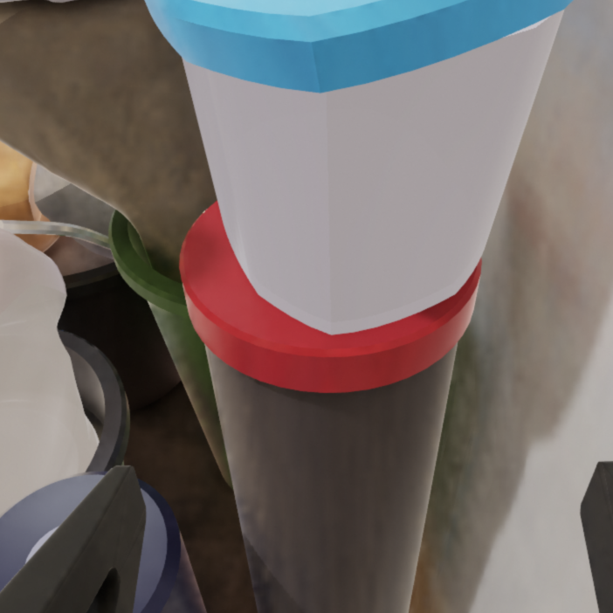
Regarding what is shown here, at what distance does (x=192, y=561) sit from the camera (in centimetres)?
42.6

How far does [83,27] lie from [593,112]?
19.9 cm

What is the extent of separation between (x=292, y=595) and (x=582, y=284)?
0.184 meters

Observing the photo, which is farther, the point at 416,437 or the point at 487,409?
the point at 487,409

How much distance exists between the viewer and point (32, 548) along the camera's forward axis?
0.225 metres

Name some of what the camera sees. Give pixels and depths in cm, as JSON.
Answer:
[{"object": "tall canister", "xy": [368, 465], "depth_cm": 20.8}]

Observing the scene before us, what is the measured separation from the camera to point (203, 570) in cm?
42.2

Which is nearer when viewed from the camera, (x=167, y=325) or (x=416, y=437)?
(x=416, y=437)

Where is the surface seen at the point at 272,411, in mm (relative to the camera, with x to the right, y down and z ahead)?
(-10, 32, 193)

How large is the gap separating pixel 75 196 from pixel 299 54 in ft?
0.998

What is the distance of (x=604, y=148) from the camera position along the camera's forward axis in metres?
0.166

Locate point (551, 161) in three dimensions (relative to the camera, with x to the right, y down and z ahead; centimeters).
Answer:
(7.8, -4.6, 19.7)

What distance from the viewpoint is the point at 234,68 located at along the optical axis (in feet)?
0.368

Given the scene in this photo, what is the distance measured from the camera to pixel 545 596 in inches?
9.36

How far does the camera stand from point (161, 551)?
223 mm

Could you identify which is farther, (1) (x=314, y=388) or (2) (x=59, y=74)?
(2) (x=59, y=74)

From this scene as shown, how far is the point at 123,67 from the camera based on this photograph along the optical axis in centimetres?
27.1

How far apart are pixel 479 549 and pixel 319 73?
277mm
